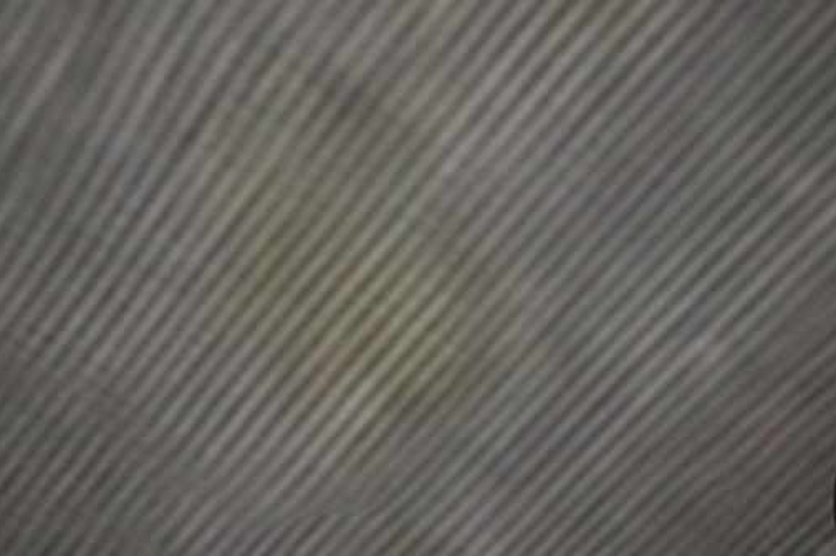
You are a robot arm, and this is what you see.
the spot at pixel (177, 349) approach-axis distance ahead of gripper = 3.1 inches
tip-to-spot at pixel (196, 495) offset = left by 1.2 inches, down by 3.3 inches, forward by 3.0 inches
the spot at pixel (502, 530) along-axis offset from the fingertips = 3.0 inches
end effector aim correction toward the spot at pixel (502, 530) = right by 0.8 inches, down by 3.5 inches
end effector centering move for the spot at pixel (177, 349) = left by 1.2 inches, down by 2.2 inches
